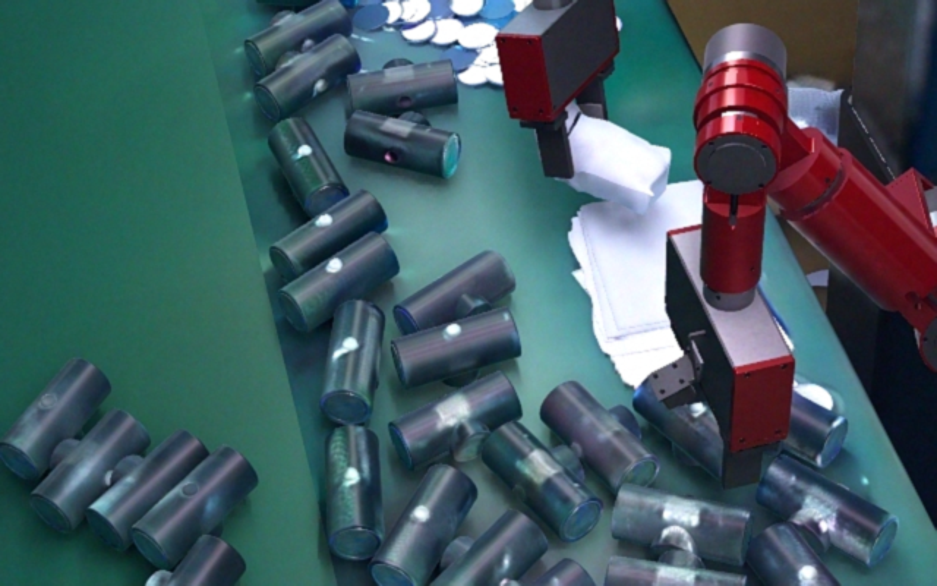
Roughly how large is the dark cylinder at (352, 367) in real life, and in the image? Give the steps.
Real size ~ 11.8 cm
Endpoints: (343, 424), (364, 300)
Size in pixels = sqrt((364 - 343)**2 + (424 - 300)**2) = 126 px
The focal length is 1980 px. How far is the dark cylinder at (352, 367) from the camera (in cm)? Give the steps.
Depth = focal length * real size / size in pixels = 1980 * 11.8 / 126 = 185.4 cm
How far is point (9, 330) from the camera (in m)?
1.888
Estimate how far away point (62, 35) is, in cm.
219.7
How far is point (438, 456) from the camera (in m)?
1.712
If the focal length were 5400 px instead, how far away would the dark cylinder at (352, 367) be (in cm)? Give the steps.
Depth = focal length * real size / size in pixels = 5400 * 11.8 / 126 = 505.7 cm
